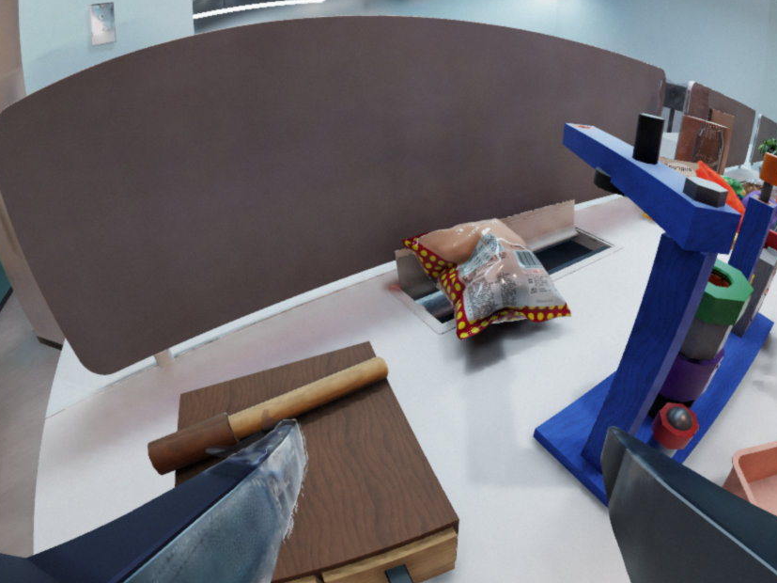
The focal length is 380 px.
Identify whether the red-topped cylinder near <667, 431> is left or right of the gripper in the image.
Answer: right
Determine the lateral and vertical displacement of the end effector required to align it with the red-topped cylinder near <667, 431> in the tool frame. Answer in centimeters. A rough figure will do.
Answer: 16 cm to the right / 10 cm down
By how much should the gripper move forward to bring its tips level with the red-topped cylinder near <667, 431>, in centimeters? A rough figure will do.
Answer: 13 cm
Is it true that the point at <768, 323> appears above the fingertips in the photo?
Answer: yes
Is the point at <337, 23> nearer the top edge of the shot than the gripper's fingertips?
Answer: yes
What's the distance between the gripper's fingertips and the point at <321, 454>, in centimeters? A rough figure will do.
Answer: 16 cm
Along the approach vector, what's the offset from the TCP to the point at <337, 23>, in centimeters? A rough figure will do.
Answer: 33 cm
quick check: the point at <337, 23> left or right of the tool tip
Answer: left
